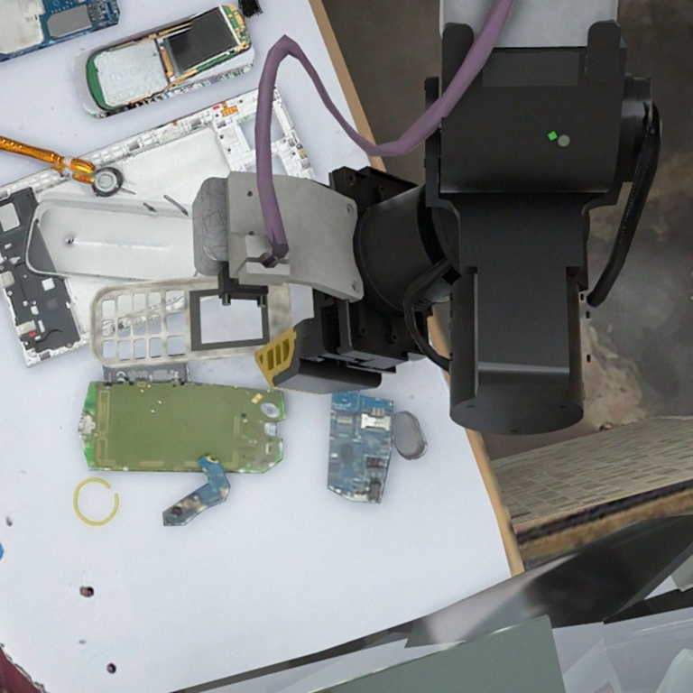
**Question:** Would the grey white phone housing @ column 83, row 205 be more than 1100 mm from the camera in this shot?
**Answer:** no

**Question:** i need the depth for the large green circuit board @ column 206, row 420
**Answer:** Maybe 665 mm.

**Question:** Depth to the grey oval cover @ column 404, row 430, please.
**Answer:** Around 660 mm.

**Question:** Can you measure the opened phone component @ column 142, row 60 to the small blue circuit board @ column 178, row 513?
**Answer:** The distance is about 300 mm.

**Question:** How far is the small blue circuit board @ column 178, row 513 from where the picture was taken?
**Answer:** It's roughly 656 mm from the lens.

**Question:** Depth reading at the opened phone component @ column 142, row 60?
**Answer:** I'd say 726 mm.

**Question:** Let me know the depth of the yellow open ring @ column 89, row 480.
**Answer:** That's 665 mm.

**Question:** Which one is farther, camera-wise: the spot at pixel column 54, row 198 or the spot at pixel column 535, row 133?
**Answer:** The spot at pixel column 54, row 198 is the more distant one.

